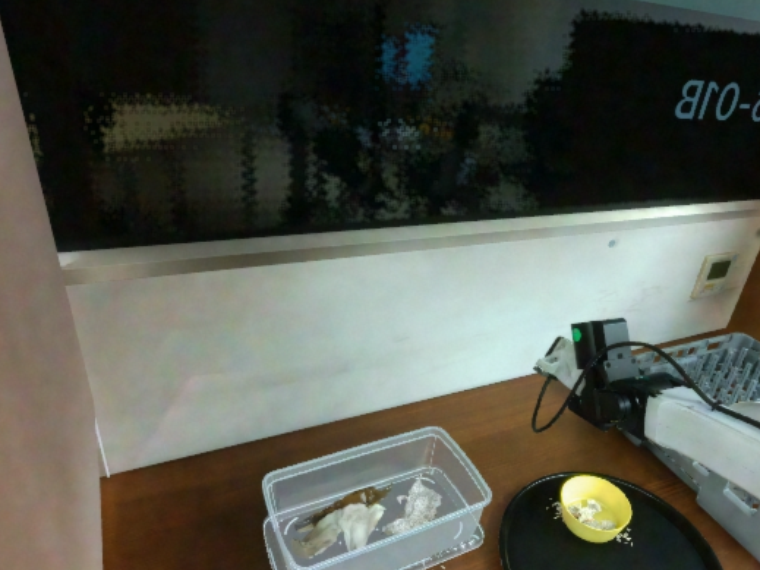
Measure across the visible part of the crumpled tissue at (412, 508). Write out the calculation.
Actual span ~ 10.7 cm
Edges: (387, 533), (433, 490)
Span in pixels = sqrt((433 - 387)**2 + (533 - 490)**2) = 63 px
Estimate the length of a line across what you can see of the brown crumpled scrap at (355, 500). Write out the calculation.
Actual span ~ 15.6 cm
Edges: (294, 524), (390, 488)
Span in pixels = sqrt((390 - 294)**2 + (524 - 488)**2) = 103 px
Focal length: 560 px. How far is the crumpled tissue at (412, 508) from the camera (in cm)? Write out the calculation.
Distance = focal length * actual span / span in pixels = 560 * 10.7 / 63 = 95.1 cm
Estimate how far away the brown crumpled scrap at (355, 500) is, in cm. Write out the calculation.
Distance = focal length * actual span / span in pixels = 560 * 15.6 / 103 = 84.8 cm
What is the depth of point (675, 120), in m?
1.24
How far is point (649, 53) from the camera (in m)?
1.12
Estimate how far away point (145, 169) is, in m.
0.79
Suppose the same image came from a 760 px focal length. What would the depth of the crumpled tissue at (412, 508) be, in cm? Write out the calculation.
Distance = focal length * actual span / span in pixels = 760 * 10.7 / 63 = 129.1 cm
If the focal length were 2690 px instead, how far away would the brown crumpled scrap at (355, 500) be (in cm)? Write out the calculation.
Distance = focal length * actual span / span in pixels = 2690 * 15.6 / 103 = 407.4 cm
